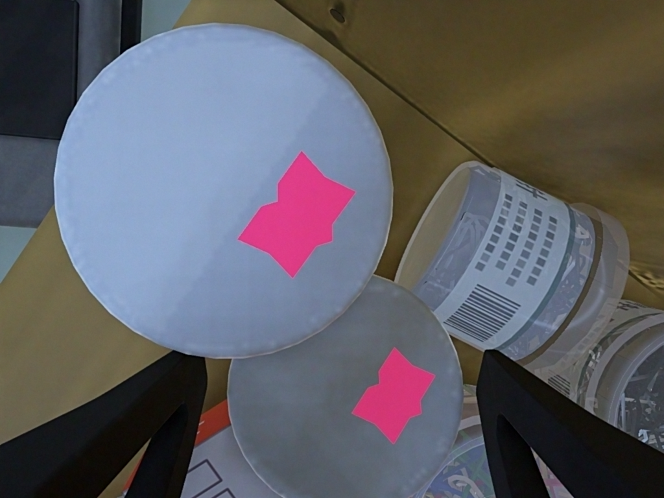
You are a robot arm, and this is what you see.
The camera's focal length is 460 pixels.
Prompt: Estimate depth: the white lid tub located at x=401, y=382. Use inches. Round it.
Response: Depth: 4 in.

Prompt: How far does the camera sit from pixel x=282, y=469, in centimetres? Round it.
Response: Roughly 11 cm.

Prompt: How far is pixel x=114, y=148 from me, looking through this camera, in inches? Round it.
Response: Close to 3 in.

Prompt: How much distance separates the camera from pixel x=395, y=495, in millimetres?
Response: I'd say 103 mm.

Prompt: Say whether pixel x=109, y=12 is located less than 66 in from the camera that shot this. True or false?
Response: True

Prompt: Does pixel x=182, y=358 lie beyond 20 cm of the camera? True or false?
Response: False

